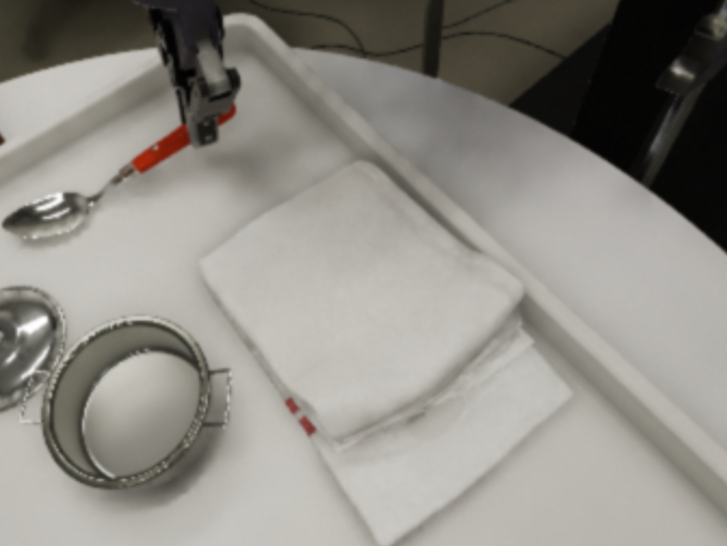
<question>As seen in the photo, which lies farther from the camera: the red-handled utensil @ column 46, row 219 or the silver pot @ column 133, row 391?</question>
<answer>The red-handled utensil.</answer>
<question>Which is closer to where the photo was taken from, point column 697, row 451 or the white folded cloth @ column 364, row 252?</question>
<answer>Point column 697, row 451.</answer>
<question>Need the farther of point column 650, row 198 and point column 522, row 98 from the camera.</question>
<answer>Point column 522, row 98.</answer>
<question>distance from camera to point column 87, row 265?</question>
<answer>420 mm.</answer>
<question>What is the true 3D distance from the red-handled utensil @ column 46, row 219 to the white folded cloth @ column 364, row 252?</question>
<answer>244 mm.</answer>
<question>For my depth test, please say which of point column 20, row 488 and point column 637, row 204 is the farther object.</question>
<answer>Point column 637, row 204.</answer>
<question>So is point column 542, row 46 further from the camera than 800 mm, would you say?</question>
<answer>Yes.</answer>
<question>how far between the silver pot @ column 133, row 391 and point column 637, row 204</question>
<answer>347 mm.</answer>
